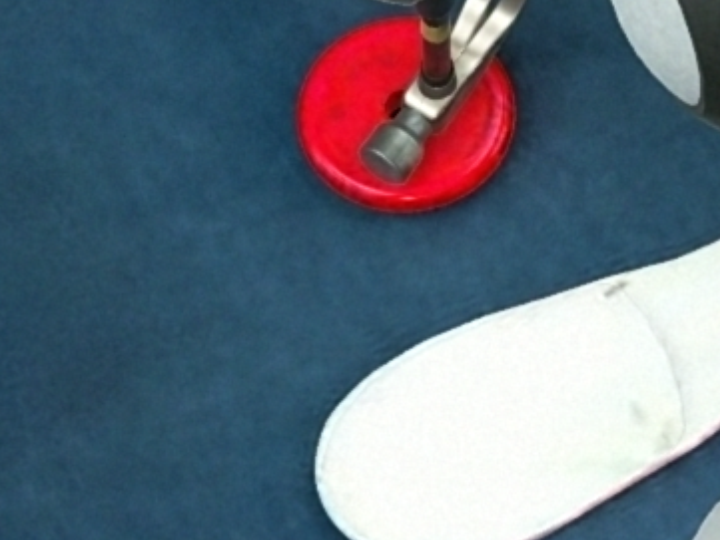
[request] Calculate the distance from the surface at (x=352, y=60) to the white shoe insole at (x=611, y=411). (in meters) Format: JSON
[reply] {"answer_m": 0.21}
[request] From the surface at (x=14, y=535), how far is the surface at (x=413, y=363) in meters? Format: JSON
[reply] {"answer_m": 0.19}
[request] How much is the distance from the surface at (x=679, y=130) to the surface at (x=148, y=138) in meters? Format: JSON
[reply] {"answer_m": 0.24}
